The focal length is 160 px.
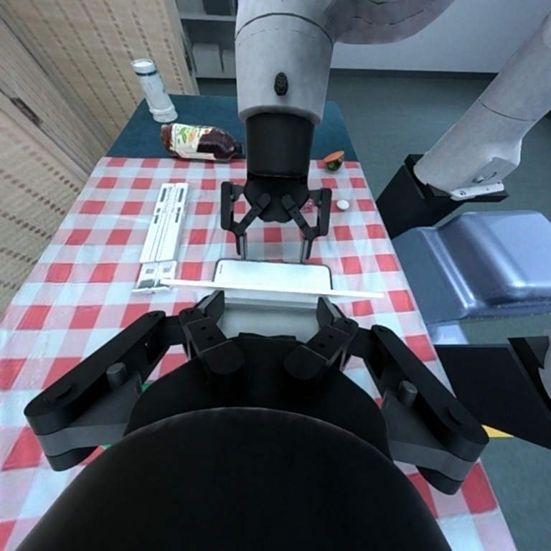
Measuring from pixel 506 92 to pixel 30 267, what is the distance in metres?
1.069

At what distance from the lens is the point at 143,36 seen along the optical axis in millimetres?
520

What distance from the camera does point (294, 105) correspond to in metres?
0.135

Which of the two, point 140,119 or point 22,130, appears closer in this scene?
point 22,130

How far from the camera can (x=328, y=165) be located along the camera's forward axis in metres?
0.426

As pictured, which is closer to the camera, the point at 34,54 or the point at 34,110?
the point at 34,110

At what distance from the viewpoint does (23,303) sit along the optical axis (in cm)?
27.7

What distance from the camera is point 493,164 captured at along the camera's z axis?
0.354m

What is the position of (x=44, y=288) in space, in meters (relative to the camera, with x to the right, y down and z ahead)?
(-0.415, 0.024, 0.288)

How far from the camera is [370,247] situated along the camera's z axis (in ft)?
1.155

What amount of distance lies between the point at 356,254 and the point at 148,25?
95.1cm

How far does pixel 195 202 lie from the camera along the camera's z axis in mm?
385

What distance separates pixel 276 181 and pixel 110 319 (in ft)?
1.139

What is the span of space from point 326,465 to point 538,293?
1.819 feet

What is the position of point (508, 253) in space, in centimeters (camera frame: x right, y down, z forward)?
(46.9, -4.4, 32.2)

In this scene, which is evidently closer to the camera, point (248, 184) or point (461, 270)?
point (248, 184)

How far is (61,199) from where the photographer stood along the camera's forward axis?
16.09 inches
